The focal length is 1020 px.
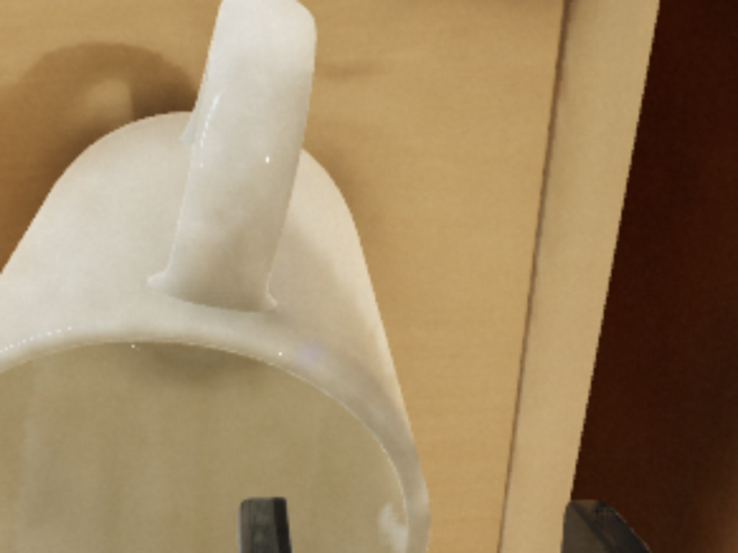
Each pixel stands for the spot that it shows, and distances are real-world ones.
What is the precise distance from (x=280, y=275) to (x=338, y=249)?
0.031m

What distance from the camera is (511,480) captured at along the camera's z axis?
30.2cm

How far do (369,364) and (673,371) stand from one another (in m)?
0.290

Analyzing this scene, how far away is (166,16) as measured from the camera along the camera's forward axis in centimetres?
22.0

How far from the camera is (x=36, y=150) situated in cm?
23.5

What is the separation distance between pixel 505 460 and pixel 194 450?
3.93 inches

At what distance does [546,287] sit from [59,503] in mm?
131

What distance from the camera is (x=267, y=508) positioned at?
0.154 m

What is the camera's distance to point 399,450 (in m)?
0.161

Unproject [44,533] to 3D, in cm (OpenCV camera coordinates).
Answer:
(-6.8, 5.4, 20.6)

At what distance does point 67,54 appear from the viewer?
223 mm

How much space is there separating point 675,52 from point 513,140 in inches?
8.51

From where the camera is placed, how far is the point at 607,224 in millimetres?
255

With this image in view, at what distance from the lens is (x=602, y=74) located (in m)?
0.233

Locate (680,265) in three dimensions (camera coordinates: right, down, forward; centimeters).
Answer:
(12.1, -0.4, 42.1)

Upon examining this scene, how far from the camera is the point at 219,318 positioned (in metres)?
0.149

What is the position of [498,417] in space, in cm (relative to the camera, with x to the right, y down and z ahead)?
(3.5, 3.9, 29.0)
